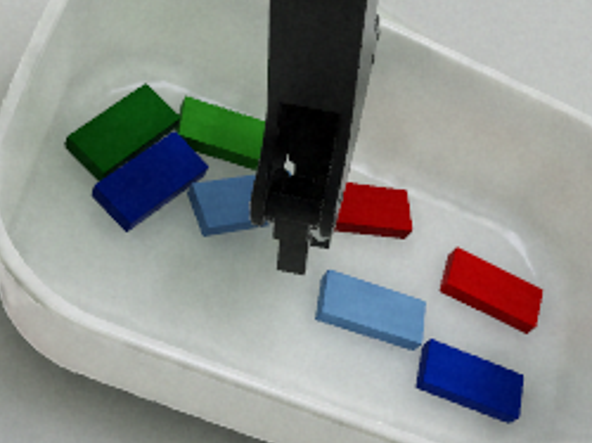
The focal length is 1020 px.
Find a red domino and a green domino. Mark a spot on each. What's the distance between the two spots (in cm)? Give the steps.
Red domino: at (479, 278), depth ≈ 41.5 cm
Green domino: at (133, 112), depth ≈ 38.5 cm
Difference across the image ≈ 14.9 cm
Depth difference = 41.5 − 38.5 = 3.0 cm
Total distance = √(difference across the image² + depth difference²) = √(14.9² + 3.0²) = 15.2 cm
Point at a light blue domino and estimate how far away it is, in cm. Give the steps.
Pixel: (372, 316)
Edge pixels: (319, 293), (423, 326)
Span in the image = √((423 − 319)² + (326 − 293)²) = 109 px
Physical span ≈ 4.3 cm
Depth = focal length × physical span / span in the image = 1020 × 4.3 / 109 = 40.2 cm
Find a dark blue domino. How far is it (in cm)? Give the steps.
Pixel: (479, 387)
Edge pixels: (419, 361), (520, 400)
Span in the image = √((520 − 419)² + (400 − 361)²) = 108 px
Physical span ≈ 4.4 cm
Depth = focal length × physical span / span in the image = 1020 × 4.4 / 108 = 41.6 cm
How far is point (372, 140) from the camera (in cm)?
42.2
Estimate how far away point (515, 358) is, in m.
0.415
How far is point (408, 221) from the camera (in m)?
0.413
